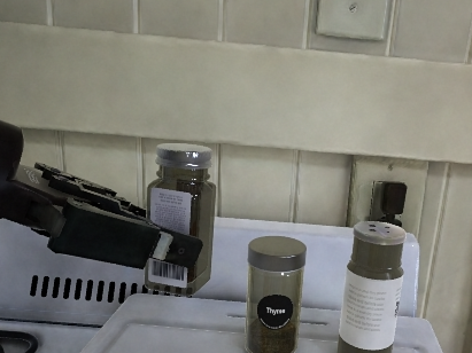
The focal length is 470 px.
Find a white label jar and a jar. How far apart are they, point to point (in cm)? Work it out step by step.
White label jar: at (368, 347), depth ~ 35.6 cm
Jar: at (276, 259), depth ~ 34.1 cm
Difference across the image ~ 9.6 cm
Depth difference = 35.6 - 34.1 = 1.5 cm
Total distance = sqrt(difference across the image**2 + depth difference**2) = sqrt(9.6**2 + 1.5**2) = 9.7 cm
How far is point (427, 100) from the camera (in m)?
0.478
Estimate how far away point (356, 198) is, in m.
0.522
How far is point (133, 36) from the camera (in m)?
0.452
